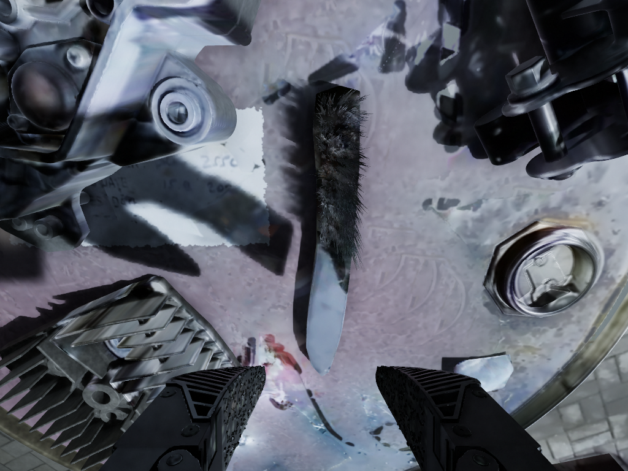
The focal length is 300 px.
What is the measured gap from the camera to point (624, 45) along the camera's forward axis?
4.68 inches

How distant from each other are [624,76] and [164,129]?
191mm

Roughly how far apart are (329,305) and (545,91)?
0.542 ft

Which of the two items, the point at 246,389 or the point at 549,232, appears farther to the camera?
the point at 549,232

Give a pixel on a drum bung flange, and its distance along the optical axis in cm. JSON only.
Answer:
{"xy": [497, 270], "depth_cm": 22.2}

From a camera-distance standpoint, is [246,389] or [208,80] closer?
[246,389]

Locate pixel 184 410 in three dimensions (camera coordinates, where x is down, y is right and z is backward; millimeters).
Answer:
(57, -43, -100)

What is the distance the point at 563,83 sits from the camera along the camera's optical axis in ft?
0.416

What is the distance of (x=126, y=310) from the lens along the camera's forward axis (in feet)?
0.690

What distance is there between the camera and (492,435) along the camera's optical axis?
8.8 centimetres

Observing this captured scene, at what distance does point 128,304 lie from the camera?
21.7 cm

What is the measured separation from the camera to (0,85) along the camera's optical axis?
129 mm

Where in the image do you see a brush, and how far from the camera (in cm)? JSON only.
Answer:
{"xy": [324, 343], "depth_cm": 22.8}

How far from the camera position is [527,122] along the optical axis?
0.168 metres

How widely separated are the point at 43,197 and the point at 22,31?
7.5 cm

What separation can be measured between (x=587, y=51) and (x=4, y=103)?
0.258 metres

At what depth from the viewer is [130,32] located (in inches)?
4.36

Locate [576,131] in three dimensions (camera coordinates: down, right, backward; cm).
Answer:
(-5.3, 13.5, -15.6)

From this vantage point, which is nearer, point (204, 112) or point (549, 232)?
point (204, 112)
